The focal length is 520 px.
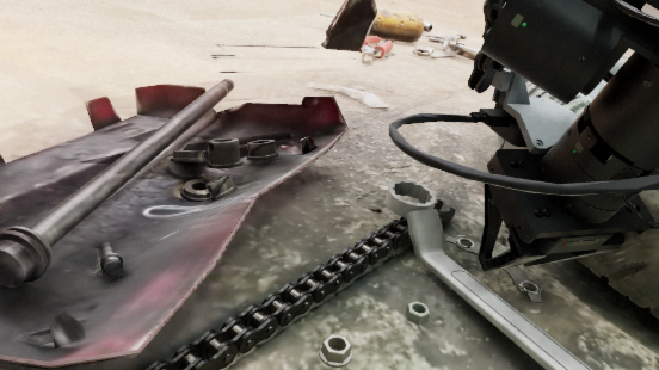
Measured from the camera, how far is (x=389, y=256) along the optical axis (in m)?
0.408

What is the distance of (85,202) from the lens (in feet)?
1.031

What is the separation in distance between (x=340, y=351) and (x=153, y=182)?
220 millimetres

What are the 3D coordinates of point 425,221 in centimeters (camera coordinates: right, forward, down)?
(7.7, 40.6, 2.9)

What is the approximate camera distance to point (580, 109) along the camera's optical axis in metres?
0.430

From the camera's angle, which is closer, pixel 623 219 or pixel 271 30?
pixel 623 219

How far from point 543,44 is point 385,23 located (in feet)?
2.914

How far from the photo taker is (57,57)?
69.2cm

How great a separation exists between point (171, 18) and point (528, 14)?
853mm

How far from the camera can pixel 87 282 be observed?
0.306 meters

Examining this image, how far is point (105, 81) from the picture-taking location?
64.5 centimetres

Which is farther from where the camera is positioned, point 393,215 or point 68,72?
point 68,72

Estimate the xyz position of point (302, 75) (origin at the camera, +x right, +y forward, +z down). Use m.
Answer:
(-0.040, 0.800, -0.168)

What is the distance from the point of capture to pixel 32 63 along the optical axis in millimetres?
659

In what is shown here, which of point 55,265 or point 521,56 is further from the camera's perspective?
point 55,265

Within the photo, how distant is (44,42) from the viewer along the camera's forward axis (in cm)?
73.9

